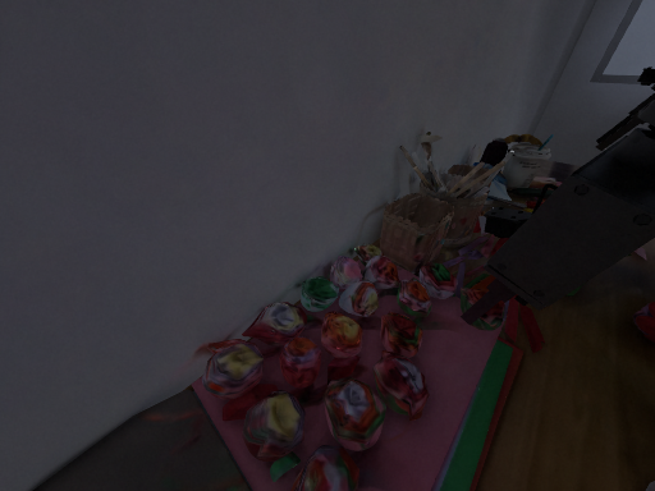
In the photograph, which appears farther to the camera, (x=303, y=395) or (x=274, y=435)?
(x=303, y=395)

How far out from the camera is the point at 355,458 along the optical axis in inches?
8.07

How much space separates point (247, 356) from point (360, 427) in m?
0.114

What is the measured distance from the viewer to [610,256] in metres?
0.127

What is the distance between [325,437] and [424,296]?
0.593ft

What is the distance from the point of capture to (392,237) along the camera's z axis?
39.6 cm

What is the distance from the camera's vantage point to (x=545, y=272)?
0.152 m

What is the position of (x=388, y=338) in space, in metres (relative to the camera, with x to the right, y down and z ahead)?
(0.062, 0.094, 0.254)

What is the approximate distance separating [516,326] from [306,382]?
0.919 ft

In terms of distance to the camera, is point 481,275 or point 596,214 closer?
point 596,214

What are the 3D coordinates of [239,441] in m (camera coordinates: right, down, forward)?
(-0.074, 0.166, 0.212)

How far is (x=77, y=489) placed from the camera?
18.5cm

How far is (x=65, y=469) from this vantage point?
0.193 metres

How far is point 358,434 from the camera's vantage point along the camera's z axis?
0.190 metres

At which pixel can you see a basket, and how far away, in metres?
(412,224), 0.358 metres

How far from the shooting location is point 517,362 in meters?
0.282

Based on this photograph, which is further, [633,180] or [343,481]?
[343,481]

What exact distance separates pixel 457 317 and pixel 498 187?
47.6 centimetres
